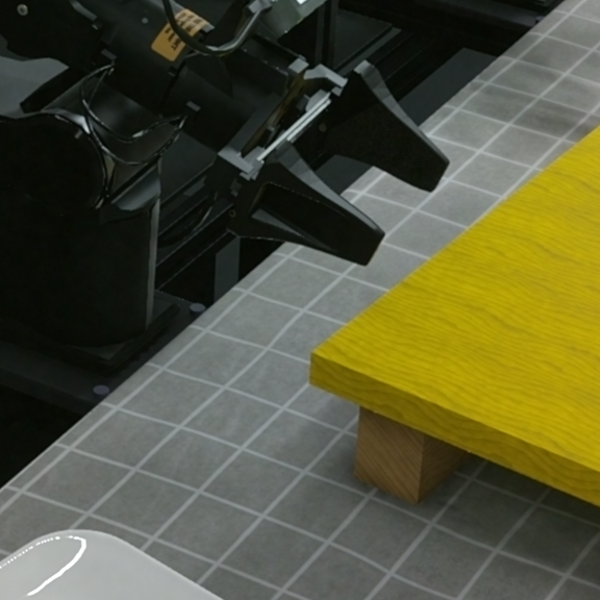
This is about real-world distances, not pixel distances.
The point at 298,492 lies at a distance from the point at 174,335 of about 0.17 meters.
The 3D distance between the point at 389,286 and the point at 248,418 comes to 0.17 meters.
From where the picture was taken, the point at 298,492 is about 1.25 meters away.
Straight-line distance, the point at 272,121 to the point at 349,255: 0.09 meters.
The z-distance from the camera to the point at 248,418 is 1.31 meters.
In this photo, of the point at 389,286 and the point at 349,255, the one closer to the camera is the point at 349,255.
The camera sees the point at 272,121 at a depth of 1.24 meters.
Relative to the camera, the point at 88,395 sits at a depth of 1.33 meters.
